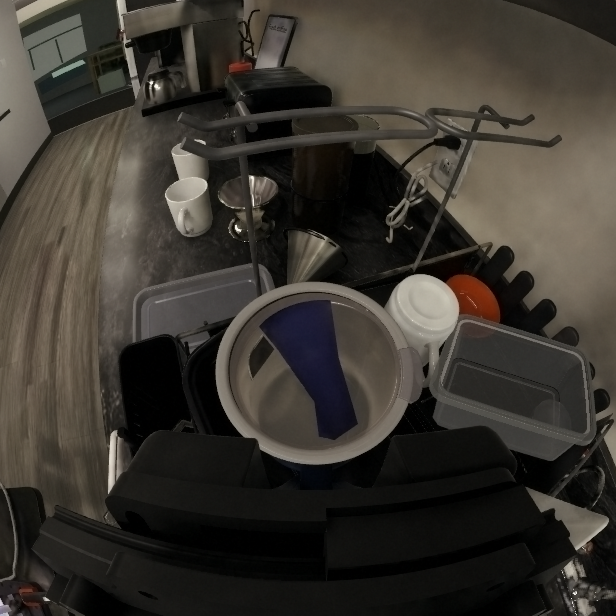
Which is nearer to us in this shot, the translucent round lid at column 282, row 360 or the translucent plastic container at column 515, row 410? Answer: The translucent round lid.
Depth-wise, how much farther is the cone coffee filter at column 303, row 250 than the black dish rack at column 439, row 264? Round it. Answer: Approx. 8 cm.
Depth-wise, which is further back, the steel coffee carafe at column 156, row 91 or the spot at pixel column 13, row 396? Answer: The spot at pixel column 13, row 396.
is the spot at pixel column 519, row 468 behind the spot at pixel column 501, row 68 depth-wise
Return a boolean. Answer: True
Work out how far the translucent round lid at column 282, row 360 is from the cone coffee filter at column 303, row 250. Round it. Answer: Approx. 30 cm.
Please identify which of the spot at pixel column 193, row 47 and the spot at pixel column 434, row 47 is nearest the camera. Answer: The spot at pixel column 434, row 47.
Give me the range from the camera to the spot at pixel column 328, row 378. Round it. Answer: Approx. 14 cm.
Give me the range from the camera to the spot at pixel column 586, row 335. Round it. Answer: Approx. 27 cm.
